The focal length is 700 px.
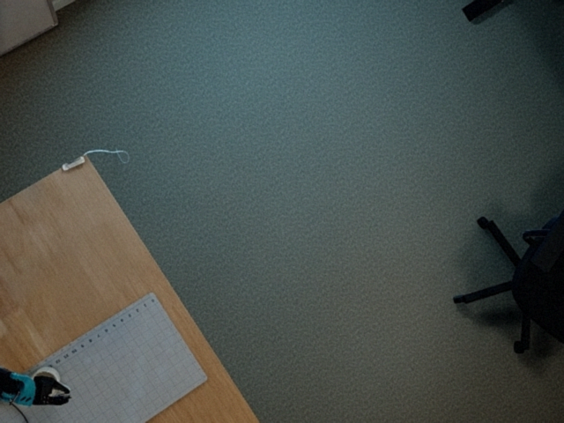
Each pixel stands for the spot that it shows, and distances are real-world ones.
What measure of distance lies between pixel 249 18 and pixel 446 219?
125.5 cm

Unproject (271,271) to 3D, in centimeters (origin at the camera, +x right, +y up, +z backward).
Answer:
(-4.3, -25.8, -300.9)

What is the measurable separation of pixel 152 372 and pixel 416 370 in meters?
1.50

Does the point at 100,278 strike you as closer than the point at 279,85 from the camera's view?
Yes

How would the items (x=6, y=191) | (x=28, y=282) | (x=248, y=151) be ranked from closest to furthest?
(x=28, y=282) → (x=6, y=191) → (x=248, y=151)

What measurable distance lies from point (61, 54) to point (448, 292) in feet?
6.44

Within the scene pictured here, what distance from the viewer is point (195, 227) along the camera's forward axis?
2.95 metres

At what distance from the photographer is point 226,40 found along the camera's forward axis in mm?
3027

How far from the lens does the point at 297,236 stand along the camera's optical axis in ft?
9.98

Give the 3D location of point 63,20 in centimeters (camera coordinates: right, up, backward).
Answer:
(-89.6, 78.4, -288.8)

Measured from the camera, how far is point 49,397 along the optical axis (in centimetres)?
169.0

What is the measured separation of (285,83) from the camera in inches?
120.96

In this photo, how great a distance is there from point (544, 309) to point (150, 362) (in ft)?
5.18

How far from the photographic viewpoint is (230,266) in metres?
2.97

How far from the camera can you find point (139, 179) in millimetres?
2915

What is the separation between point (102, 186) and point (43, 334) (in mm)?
443

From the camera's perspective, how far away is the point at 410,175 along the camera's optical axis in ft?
10.40

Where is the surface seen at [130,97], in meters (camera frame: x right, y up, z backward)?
(-0.629, 0.475, -2.927)

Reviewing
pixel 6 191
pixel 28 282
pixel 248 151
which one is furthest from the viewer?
pixel 248 151

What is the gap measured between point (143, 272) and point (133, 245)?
83 mm

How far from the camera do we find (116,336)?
6.531 feet

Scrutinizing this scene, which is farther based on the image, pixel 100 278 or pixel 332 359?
pixel 332 359

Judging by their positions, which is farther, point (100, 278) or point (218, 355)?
point (218, 355)
